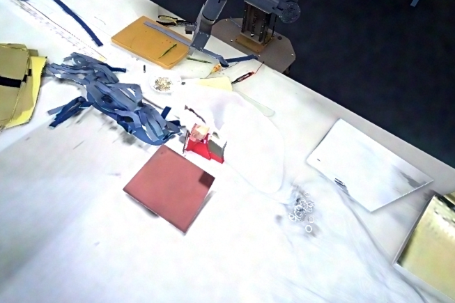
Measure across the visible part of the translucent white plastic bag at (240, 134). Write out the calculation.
Actual size ≈ 45.3 cm
Opposite edges: (189, 83), (282, 176)
Size in pixels = √((282 - 189)² + (176 - 83)²) = 132 px
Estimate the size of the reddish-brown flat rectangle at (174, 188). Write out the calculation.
Actual size ≈ 21.2 cm
Opposite edges: (142, 166), (200, 205)
Size in pixels = √((200 - 142)² + (205 - 166)²) = 70 px
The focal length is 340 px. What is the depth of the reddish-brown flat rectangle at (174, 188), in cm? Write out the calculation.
Depth = focal length · actual size / size in pixels = 340 · 21.2 / 70 = 103.0 cm
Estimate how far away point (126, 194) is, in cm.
96.2
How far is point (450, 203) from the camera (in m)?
1.01
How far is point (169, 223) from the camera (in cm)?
92.1
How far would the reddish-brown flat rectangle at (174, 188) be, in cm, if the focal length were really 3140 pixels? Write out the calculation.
Depth = focal length · actual size / size in pixels = 3140 · 21.2 / 70 = 951.0 cm
